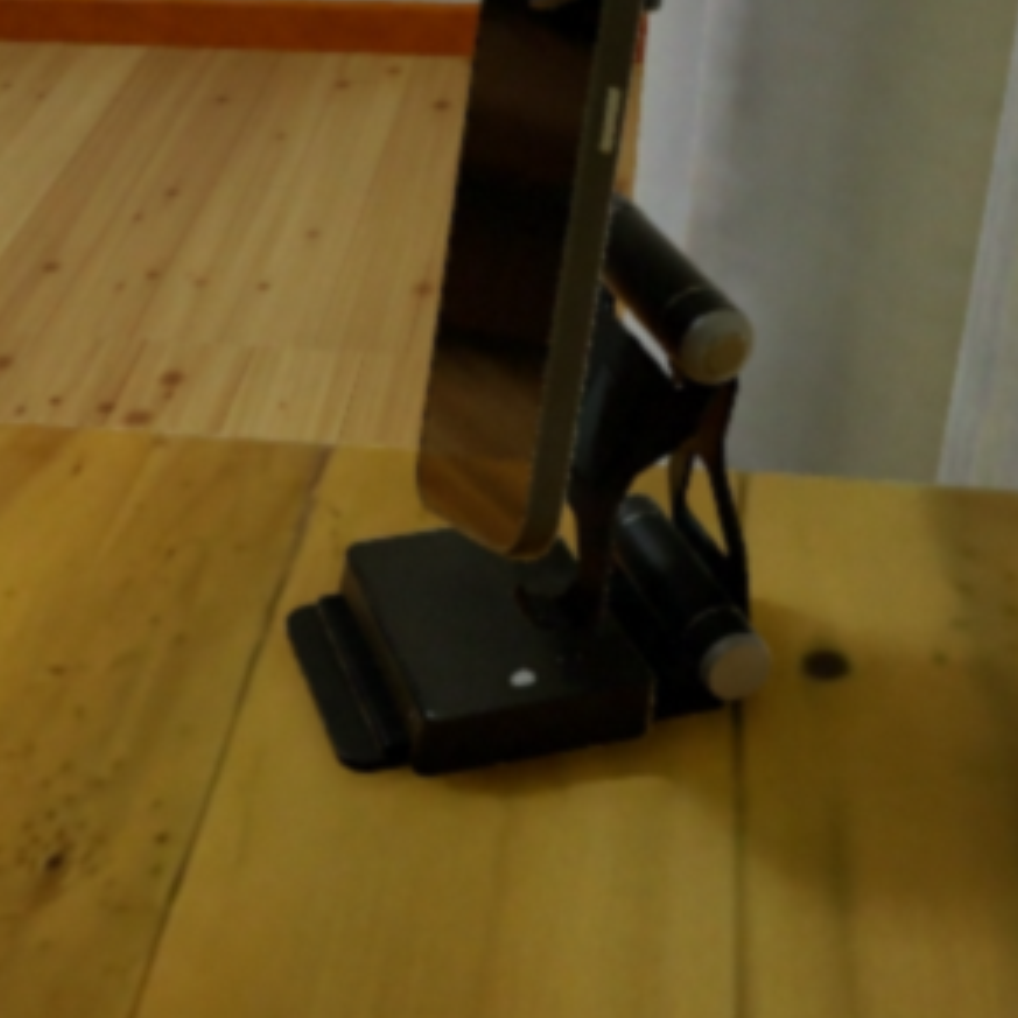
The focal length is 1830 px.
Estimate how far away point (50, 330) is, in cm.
198.2
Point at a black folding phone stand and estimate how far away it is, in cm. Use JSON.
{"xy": [554, 659], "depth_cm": 53.4}
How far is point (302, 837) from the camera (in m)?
0.505
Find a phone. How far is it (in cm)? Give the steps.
Location: (568, 106)
Endpoints: (484, 545), (561, 7)
Size in the image = √((561 − 484)² + (545 − 7)²) = 543 px
Physical size ≈ 13.7 cm
Distance from the camera = focal length × physical size / size in the image = 1830 × 13.7 / 543 = 46.2 cm
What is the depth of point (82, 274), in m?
2.097
